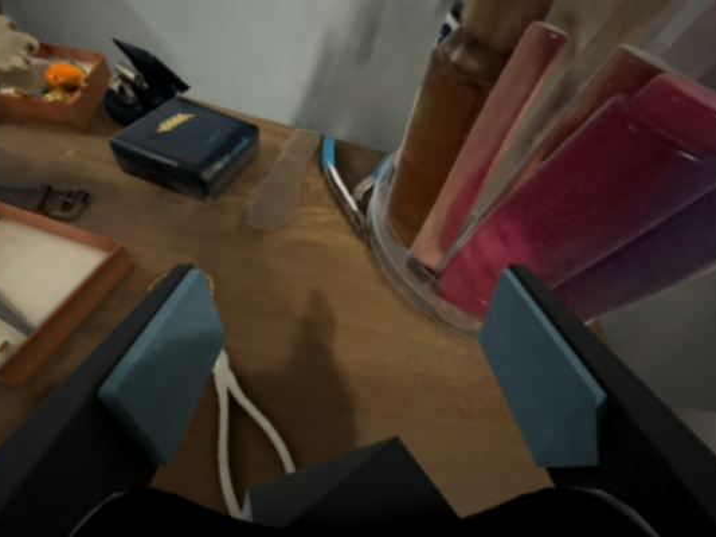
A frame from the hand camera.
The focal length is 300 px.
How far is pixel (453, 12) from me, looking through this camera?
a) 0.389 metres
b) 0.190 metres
b) 0.190 metres

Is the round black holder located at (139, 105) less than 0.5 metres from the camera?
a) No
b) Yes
b) Yes

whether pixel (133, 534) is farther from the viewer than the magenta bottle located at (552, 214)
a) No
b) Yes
a) No

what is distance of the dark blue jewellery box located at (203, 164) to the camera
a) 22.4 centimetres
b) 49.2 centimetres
a) 22.4 centimetres

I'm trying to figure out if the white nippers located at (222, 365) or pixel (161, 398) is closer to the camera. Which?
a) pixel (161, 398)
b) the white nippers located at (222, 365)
a) pixel (161, 398)

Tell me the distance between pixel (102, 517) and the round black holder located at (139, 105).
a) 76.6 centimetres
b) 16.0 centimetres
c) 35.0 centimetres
c) 35.0 centimetres

